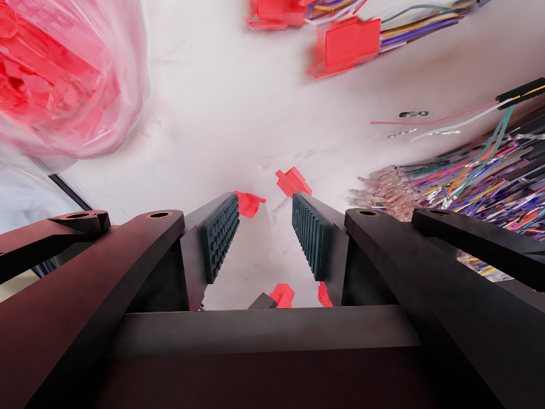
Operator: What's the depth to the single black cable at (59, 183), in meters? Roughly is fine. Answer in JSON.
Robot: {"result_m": 0.24}
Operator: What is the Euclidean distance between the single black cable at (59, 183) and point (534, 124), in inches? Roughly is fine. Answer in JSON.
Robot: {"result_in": 19}
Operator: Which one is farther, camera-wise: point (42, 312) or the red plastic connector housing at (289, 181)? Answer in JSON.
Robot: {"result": "red plastic connector housing at (289, 181)"}
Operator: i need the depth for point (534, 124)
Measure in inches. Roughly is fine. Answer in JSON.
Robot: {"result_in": 4}
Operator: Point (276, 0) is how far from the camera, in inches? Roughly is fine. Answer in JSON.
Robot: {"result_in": 4}
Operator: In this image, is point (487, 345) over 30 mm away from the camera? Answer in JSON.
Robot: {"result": false}
